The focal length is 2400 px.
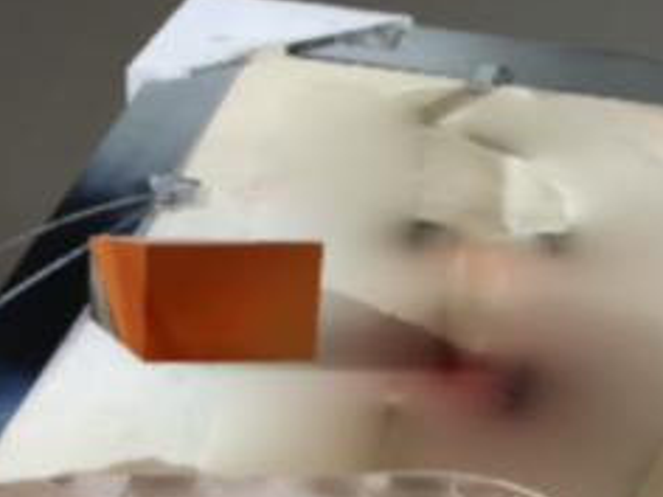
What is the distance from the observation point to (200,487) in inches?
28.10

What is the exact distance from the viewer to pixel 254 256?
83.8cm

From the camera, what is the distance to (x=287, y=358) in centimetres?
86.8

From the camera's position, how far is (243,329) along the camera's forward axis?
0.859m

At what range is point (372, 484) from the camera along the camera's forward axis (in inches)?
28.11
